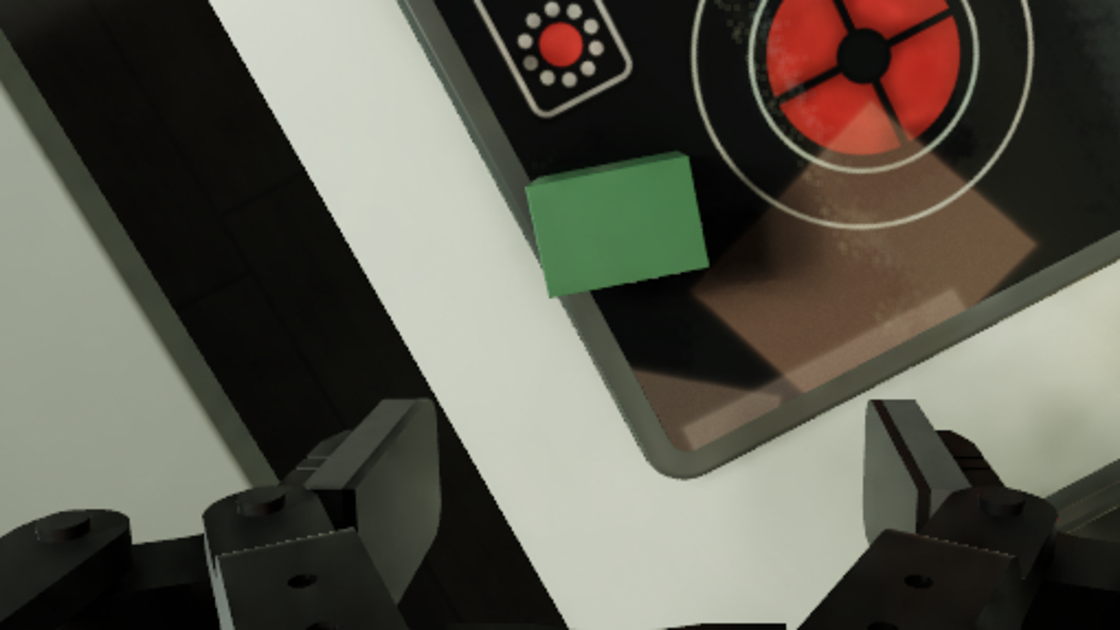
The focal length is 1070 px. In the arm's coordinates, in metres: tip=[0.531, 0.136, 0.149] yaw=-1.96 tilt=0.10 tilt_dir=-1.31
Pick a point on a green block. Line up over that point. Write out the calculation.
Green block: at (631, 244)
Going straight down, the gripper lands at: (634, 315)
Gap right in the image ≈ -0.002 m
Gap up in the image ≈ 0.023 m
Image right, in the arm's axes = (cos(yaw), sin(yaw)) = (cos(-1.96), sin(-1.96)) = (-0.379, -0.925)
Image up, in the arm's axes = (-sin(yaw), cos(yaw)) = (0.925, -0.379)
Move = gap right · image right + gap up · image up = -0.002 · (-0.379, -0.925) + 0.023 · (0.925, -0.379) = (0.022, -0.007) m
Target = tip + move = (0.531, 0.136) + (0.022, -0.007) = (0.553, 0.129) m
Length of the move = √(0.022² + (-0.007)²) = 0.023 m
Lined up to begin with (within 0.02 m)? 0.023 ≥ 0.02, so no
